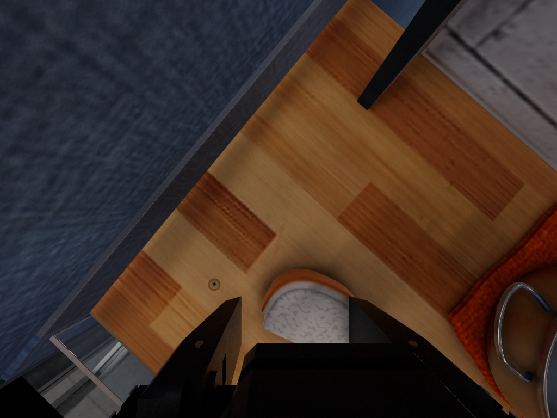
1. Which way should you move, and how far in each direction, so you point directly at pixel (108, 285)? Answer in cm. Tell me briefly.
Go 11.2 cm left and 1.2 cm up.
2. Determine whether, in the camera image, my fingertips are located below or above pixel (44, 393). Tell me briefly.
In the camera image, the fingertips are above pixel (44, 393).
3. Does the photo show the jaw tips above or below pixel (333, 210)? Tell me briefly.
In the photo, the jaw tips are below pixel (333, 210).
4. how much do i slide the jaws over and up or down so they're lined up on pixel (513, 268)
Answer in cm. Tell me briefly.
13.3 cm right and 2.2 cm up should do it.
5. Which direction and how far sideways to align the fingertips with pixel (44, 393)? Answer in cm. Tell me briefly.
My estimate is 23.7 cm left.
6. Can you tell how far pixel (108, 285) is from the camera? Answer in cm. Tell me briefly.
The camera is 11.3 cm from pixel (108, 285).
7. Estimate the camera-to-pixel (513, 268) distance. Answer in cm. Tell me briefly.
Approximately 11.2 cm.
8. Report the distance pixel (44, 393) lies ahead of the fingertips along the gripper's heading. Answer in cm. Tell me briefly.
Pixel (44, 393) is 8.8 cm ahead.
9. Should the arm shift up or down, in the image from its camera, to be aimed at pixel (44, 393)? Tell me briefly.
It's down.
